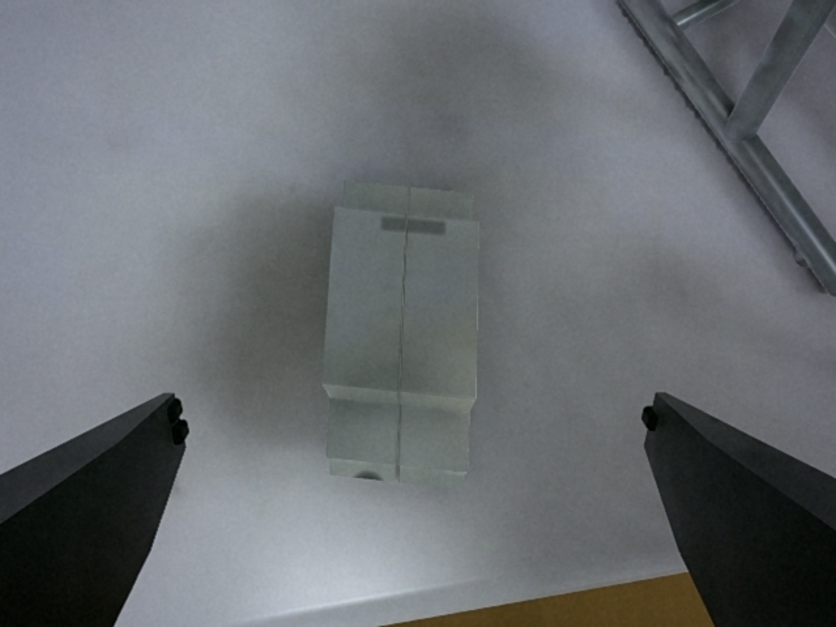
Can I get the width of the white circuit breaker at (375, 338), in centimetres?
3.2 cm
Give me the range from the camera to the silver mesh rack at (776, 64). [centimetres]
14.1 cm
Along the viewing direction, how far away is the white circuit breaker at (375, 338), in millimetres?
115 mm
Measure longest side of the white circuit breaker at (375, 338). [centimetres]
7.1 cm
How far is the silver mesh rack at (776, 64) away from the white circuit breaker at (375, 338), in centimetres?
12.7 cm
